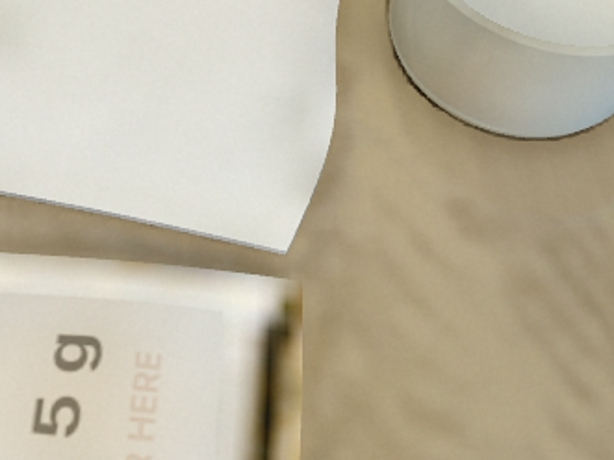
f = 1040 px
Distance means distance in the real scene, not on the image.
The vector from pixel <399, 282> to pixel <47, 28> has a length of 9.6 centimetres.
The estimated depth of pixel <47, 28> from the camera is 23.0 centimetres.
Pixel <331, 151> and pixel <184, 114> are 3.3 centimetres apart.
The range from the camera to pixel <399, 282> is 21.3 centimetres.
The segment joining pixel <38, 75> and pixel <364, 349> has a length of 9.2 centimetres.
